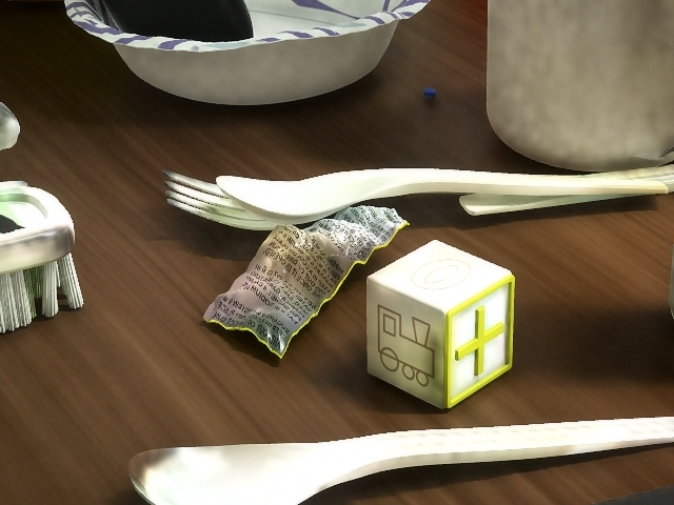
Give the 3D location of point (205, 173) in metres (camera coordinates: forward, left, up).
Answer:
(0.638, 0.045, 0.027)

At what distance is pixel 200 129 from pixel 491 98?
0.106m

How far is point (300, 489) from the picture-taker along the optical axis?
454mm

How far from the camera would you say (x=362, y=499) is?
46.2cm

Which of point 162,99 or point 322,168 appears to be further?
point 162,99

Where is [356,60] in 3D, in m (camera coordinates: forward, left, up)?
(0.692, -0.007, 0.071)

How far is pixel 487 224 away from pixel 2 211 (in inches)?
6.11

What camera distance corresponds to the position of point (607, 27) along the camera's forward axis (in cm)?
60.2

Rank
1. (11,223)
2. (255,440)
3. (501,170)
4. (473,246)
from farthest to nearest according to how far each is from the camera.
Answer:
(501,170) → (473,246) → (11,223) → (255,440)

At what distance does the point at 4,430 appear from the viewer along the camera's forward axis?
0.492m

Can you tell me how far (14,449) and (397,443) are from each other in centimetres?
10.1

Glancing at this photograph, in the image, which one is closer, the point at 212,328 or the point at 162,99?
the point at 212,328

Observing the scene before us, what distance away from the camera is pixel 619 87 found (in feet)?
2.005

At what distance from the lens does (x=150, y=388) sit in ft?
1.676

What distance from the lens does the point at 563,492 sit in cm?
46.4

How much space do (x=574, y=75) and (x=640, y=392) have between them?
14.3cm

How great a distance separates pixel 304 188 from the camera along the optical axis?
604mm
